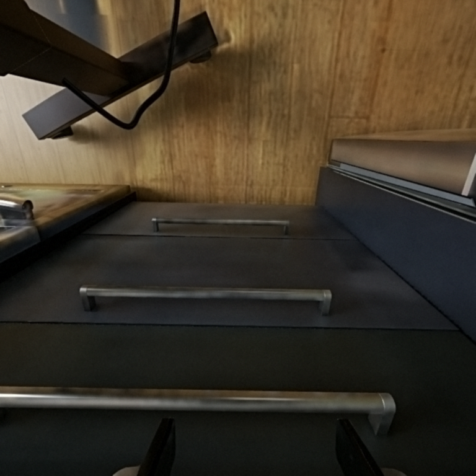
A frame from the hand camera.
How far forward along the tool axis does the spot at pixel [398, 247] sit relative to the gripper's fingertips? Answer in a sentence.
Depth-wise, along the approach, the spot at pixel [398, 247] lies in front of the fingers by 31.6 cm.
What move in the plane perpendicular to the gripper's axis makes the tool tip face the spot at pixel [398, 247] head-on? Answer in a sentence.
To line the gripper up with the spot at pixel [398, 247], it should move 28.4 cm to the right and 8.4 cm up.
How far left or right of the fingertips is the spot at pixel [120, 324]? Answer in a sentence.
The TCP must translate sideways to align with the spot at pixel [120, 324], by 16.0 cm to the left.
